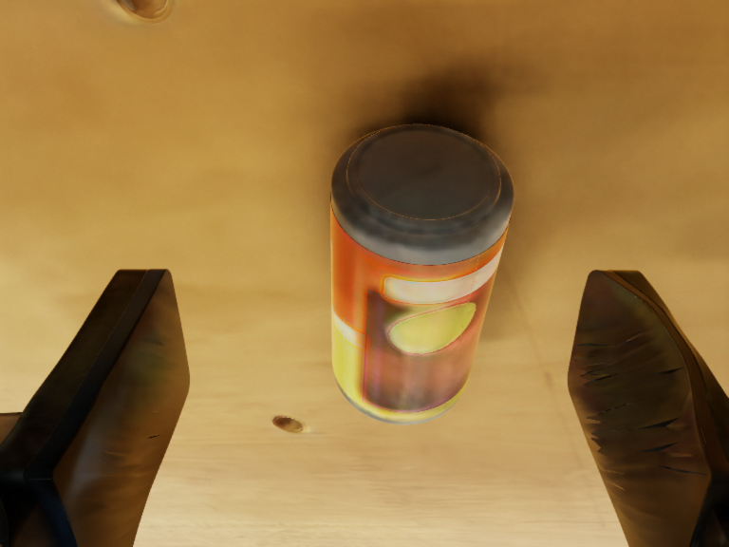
Would you say the small yellow orange can is wider than 1.5 centimeters? Return a boolean.
true
What is the distance between the camera and the small yellow orange can in cm?
~10.2 centimeters
